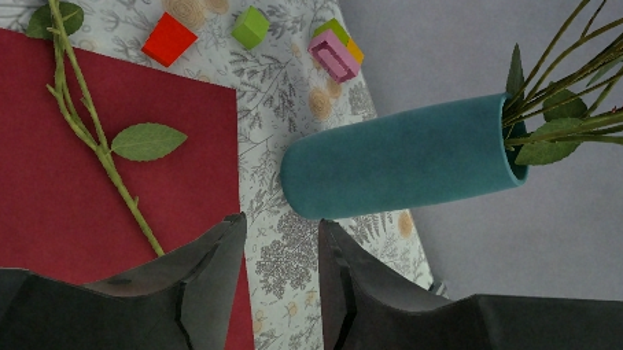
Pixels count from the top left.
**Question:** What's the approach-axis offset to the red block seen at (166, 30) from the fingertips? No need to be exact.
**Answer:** roughly 21 cm

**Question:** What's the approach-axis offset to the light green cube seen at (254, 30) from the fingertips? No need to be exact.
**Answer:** roughly 26 cm

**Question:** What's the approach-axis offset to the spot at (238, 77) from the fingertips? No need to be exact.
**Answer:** roughly 23 cm

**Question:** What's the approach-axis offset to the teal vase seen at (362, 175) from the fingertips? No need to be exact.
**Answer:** roughly 12 cm

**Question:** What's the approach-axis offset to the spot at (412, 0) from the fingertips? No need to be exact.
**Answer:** roughly 40 cm

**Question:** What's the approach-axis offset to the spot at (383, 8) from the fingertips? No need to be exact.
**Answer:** roughly 42 cm

